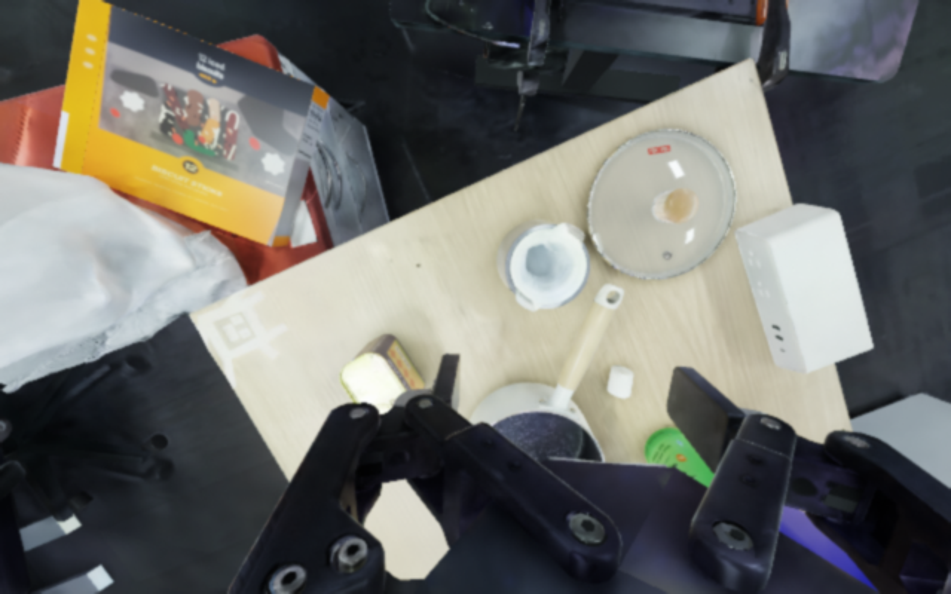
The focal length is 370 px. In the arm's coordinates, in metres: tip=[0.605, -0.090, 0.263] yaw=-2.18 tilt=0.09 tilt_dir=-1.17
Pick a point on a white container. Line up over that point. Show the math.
White container: at (552, 254)
Spot straight below the gripper: (513, 286)
Error right in the image ≈ 0.047 m
Error up in the image ≈ 0.030 m
Image right, in the arm's axes = (cos(yaw), sin(yaw)) = (cos(-2.18), sin(-2.18)) = (-0.572, -0.820)
Image up, in the arm's axes = (-sin(yaw), cos(yaw)) = (0.820, -0.572)
Move = error right · image right + error up · image up = 0.047 · (-0.572, -0.820) + 0.030 · (0.820, -0.572) = (-0.002, -0.056) m
Target = tip + move = (0.605, -0.090) + (-0.002, -0.056) = (0.603, -0.146) m
Length of the move = √((-0.002)² + (-0.056)²) = 0.056 m
Lined up before the move (within 0.02 m)? 0.056 ≥ 0.02, so no
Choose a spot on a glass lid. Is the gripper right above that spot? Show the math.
Glass lid: at (673, 180)
Spot straight below the gripper: (513, 286)
Error right in the image ≈ 0.175 m
Error up in the image ≈ 0.116 m
Image right, in the arm's axes = (cos(yaw), sin(yaw)) = (cos(-2.18), sin(-2.18)) = (-0.572, -0.820)
Image up, in the arm's axes = (-sin(yaw), cos(yaw)) = (0.820, -0.572)
Move = error right · image right + error up · image up = 0.175 · (-0.572, -0.820) + 0.116 · (0.820, -0.572) = (-0.005, -0.210) m
Target = tip + move = (0.605, -0.090) + (-0.005, -0.210) = (0.600, -0.300) m
Length of the move = √((-0.005)² + (-0.210)²) = 0.210 m
Lined up (within 0.02 m)? 0.210 ≥ 0.02, so no
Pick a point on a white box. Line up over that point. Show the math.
White box: at (826, 315)
Spot straight below the gripper: (513, 286)
Error right in the image ≈ 0.348 m
Error up in the image ≈ -0.023 m
Image right, in the arm's axes = (cos(yaw), sin(yaw)) = (cos(-2.18), sin(-2.18)) = (-0.572, -0.820)
Image up, in the arm's axes = (-sin(yaw), cos(yaw)) = (0.820, -0.572)
Move = error right · image right + error up · image up = 0.348 · (-0.572, -0.820) + (-0.023) · (0.820, -0.572) = (-0.218, -0.272) m
Target = tip + move = (0.605, -0.090) + (-0.218, -0.272) = (0.387, -0.362) m
Length of the move = √((-0.218)² + (-0.272)²) = 0.349 m
Lined up before the move (within 0.02 m)? 0.349 ≥ 0.02, so no
